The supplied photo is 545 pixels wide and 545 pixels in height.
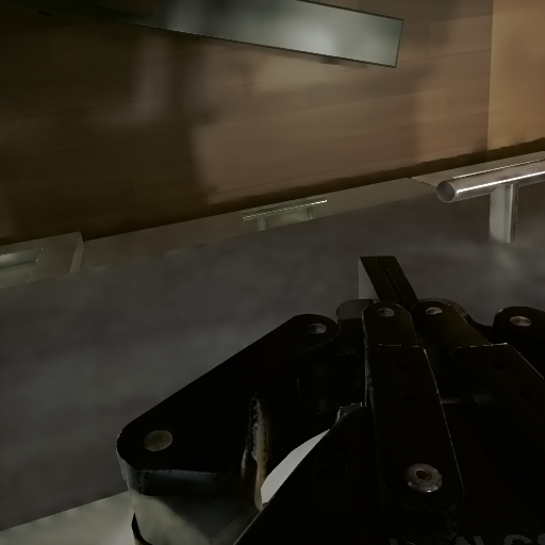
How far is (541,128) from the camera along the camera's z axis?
1.160 metres

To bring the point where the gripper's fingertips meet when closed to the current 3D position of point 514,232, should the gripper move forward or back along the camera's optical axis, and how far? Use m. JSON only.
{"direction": "forward", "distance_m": 0.052}

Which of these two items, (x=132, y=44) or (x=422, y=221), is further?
(x=132, y=44)

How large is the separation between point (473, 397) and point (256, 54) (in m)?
0.938

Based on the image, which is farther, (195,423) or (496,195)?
(496,195)

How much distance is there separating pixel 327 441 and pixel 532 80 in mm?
1255

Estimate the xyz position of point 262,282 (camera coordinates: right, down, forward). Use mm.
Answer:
(-5, 5, 229)

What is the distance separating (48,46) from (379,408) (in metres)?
0.934

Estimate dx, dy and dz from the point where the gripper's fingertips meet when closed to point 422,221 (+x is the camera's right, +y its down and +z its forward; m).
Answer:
(0.047, -0.031, 0.103)

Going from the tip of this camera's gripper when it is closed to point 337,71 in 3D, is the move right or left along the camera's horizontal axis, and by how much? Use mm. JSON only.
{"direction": "right", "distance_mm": 94}

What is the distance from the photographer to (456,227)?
26.1cm

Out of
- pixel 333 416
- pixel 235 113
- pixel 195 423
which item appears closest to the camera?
pixel 195 423

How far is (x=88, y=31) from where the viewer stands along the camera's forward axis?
33.12 inches

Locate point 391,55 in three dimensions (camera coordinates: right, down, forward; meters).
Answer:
(0.218, -0.397, 0.915)

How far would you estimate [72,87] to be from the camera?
0.864 m

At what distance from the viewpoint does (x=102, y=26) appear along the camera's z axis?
844 mm

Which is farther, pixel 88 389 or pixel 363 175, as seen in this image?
pixel 363 175

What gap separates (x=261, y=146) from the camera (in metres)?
0.991

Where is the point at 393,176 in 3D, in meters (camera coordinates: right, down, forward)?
(0.265, -0.211, 1.095)

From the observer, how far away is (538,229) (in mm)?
244

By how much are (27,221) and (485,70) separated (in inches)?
38.64

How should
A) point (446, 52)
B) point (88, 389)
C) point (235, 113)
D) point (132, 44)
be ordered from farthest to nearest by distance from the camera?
1. point (446, 52)
2. point (235, 113)
3. point (132, 44)
4. point (88, 389)

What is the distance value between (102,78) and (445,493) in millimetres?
939

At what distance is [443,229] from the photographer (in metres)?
0.260

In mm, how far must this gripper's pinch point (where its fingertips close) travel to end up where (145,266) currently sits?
141

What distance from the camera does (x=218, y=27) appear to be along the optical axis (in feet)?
2.682
